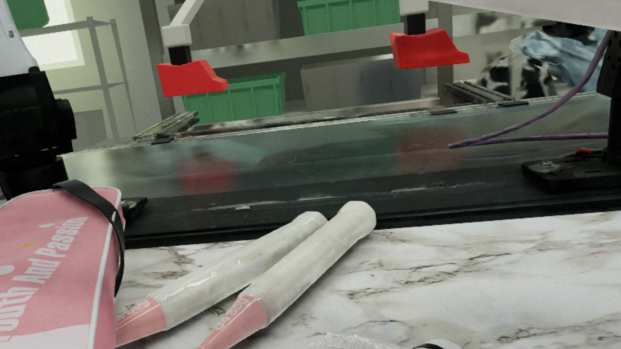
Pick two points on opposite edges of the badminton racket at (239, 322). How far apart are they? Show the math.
Physical size ≈ 1.9 cm
Opposite edges: (228, 309), (251, 334)
Apparent size = √((251 − 228)² + (334 − 309)²) = 34 px
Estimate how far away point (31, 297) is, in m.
0.264
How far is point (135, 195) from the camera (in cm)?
64.6
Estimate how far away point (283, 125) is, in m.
1.072
